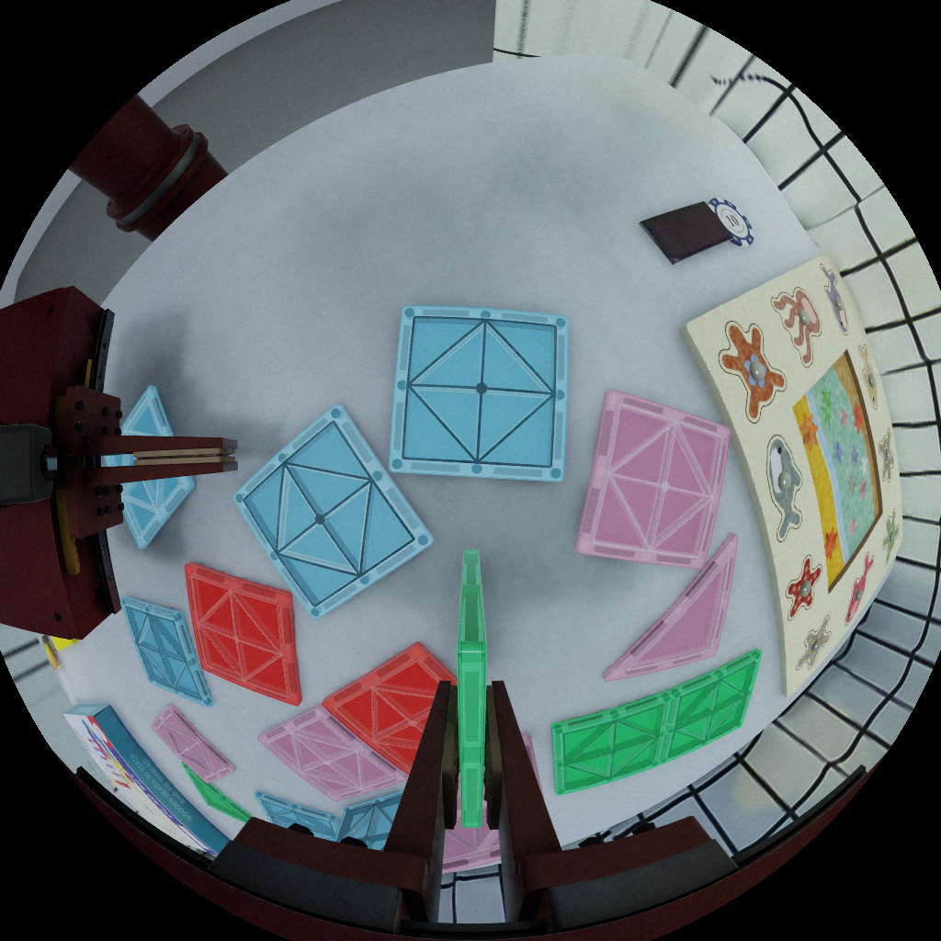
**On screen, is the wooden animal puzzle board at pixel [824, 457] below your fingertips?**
no

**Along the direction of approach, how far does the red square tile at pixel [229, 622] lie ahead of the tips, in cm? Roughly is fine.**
~6 cm

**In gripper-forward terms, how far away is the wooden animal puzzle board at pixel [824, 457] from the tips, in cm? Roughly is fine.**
~5 cm

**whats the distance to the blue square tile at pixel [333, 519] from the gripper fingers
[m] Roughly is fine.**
~0.10 m

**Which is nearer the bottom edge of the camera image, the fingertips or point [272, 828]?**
point [272, 828]

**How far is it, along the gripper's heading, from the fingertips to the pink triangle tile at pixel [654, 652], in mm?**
~62 mm

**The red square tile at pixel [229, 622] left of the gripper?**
yes

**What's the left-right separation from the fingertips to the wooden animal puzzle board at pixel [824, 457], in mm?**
right 238 mm

